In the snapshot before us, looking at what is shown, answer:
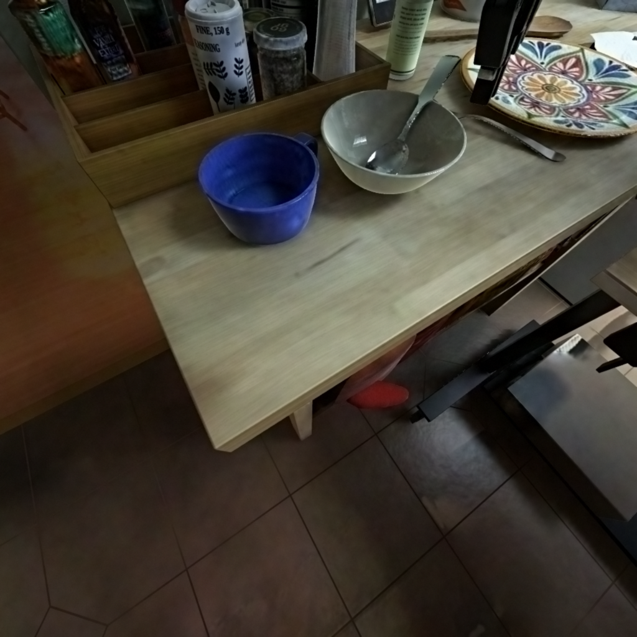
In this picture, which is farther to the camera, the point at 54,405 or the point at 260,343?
the point at 54,405

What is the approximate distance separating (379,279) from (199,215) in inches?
7.76

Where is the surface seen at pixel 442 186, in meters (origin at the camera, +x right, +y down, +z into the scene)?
(0.141, -0.150, 0.327)

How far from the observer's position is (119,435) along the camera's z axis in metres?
1.045

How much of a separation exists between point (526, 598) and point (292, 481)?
0.776 meters

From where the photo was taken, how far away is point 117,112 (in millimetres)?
345

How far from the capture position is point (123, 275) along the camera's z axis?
4.471 feet

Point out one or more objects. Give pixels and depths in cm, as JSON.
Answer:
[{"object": "blue cup", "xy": [259, 184], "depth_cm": 31.9}, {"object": "spoon", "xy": [380, 159], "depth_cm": 31.8}, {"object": "fork", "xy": [552, 155], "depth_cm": 35.4}]

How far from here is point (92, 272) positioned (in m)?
1.368

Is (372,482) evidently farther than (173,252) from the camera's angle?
Yes

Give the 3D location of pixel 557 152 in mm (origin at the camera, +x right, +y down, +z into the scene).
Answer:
(297, -206, 357)

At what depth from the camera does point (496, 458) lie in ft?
3.387

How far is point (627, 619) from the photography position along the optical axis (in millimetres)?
844

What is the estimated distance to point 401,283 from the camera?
266 mm

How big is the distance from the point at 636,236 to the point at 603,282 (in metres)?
1.041

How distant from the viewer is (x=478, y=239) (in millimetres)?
292

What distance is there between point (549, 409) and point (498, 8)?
3.507ft

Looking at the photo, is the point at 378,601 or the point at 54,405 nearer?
the point at 378,601
